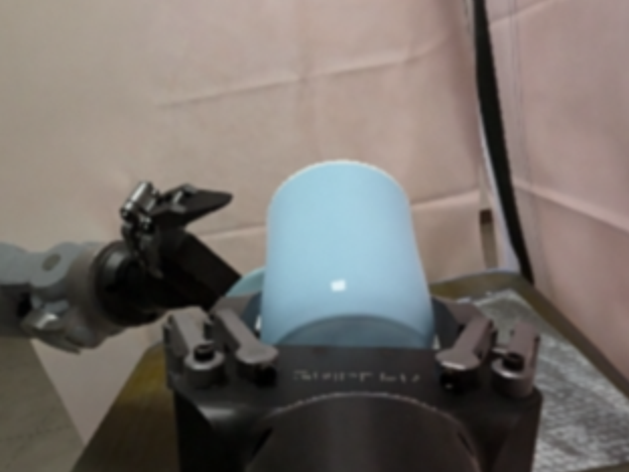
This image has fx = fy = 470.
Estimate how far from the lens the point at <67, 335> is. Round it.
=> 0.39 m
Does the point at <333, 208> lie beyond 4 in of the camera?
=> Yes
